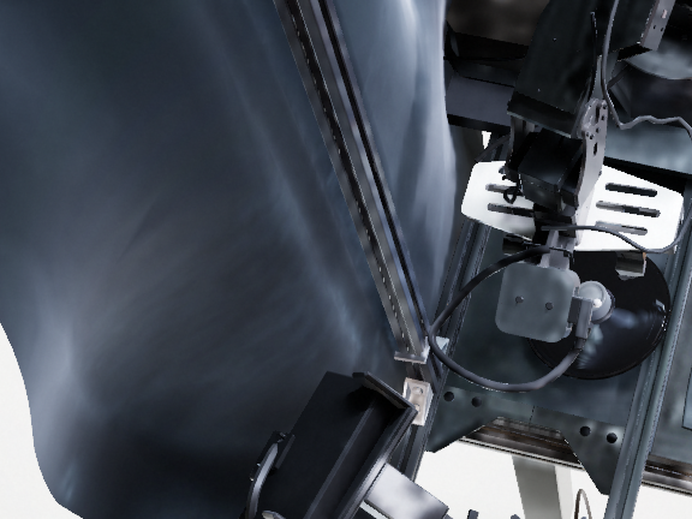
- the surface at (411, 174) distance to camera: 40.9 inches.
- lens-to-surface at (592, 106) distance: 36.3 inches.
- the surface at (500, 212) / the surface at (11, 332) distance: 19.1 inches.
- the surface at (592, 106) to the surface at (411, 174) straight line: 6.4 inches.
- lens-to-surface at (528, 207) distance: 41.1 inches.
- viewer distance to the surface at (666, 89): 46.2 inches.
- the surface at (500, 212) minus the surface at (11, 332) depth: 16.2 inches.
